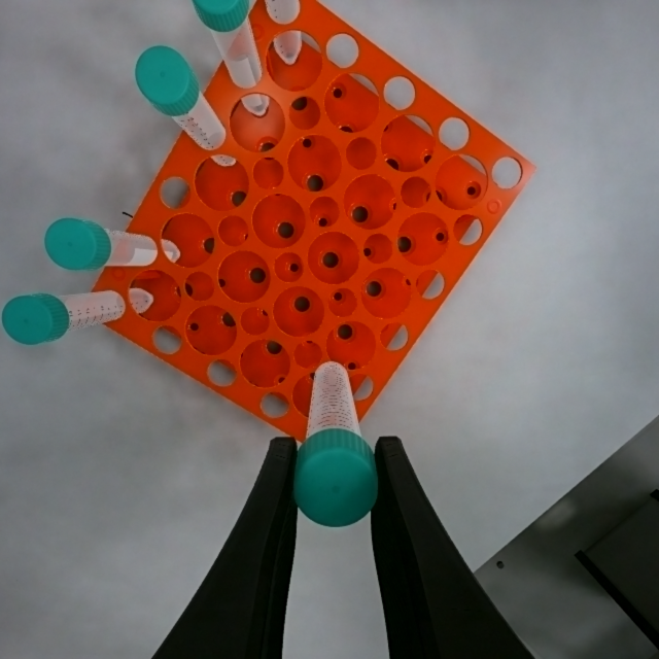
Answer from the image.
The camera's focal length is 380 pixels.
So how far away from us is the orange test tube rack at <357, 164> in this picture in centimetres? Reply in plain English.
The camera sees the orange test tube rack at <357, 164> at a depth of 25.2 centimeters.
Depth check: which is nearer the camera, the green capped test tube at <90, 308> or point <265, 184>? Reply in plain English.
Depth-wise, of the green capped test tube at <90, 308> and point <265, 184>, the nearer is the green capped test tube at <90, 308>.
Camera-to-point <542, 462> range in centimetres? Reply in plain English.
Point <542, 462> sits 30.1 centimeters from the camera.
